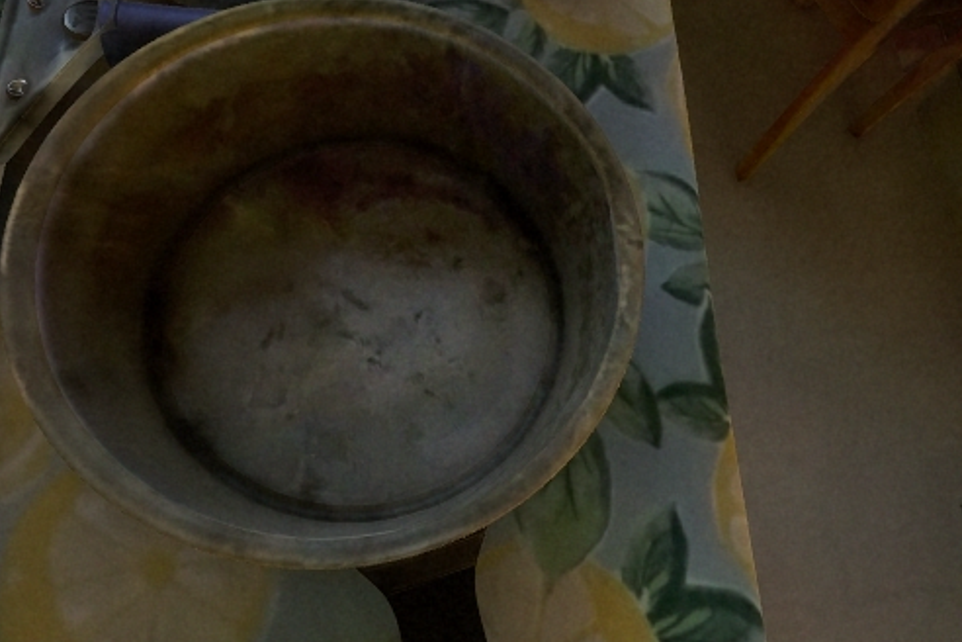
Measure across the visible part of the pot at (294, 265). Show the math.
Physical size: about 15.1 cm
Edges: (0, 255), (594, 427)
Size in the image = sqrt((594 - 0)^2 + (427 - 255)^2) = 618 px
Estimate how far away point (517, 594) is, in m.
0.188
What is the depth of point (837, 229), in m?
1.190
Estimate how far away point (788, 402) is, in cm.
104.9
